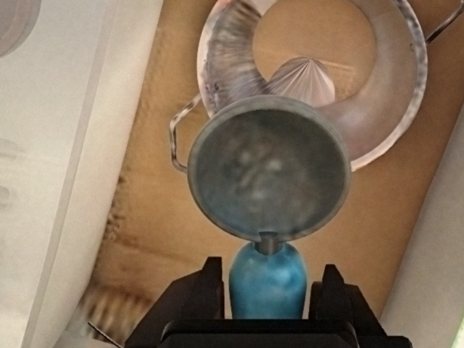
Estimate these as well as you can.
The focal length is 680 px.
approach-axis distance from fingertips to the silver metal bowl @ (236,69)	15.5 centimeters
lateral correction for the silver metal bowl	left
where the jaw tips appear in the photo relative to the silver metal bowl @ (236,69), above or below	below
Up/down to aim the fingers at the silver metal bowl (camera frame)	up
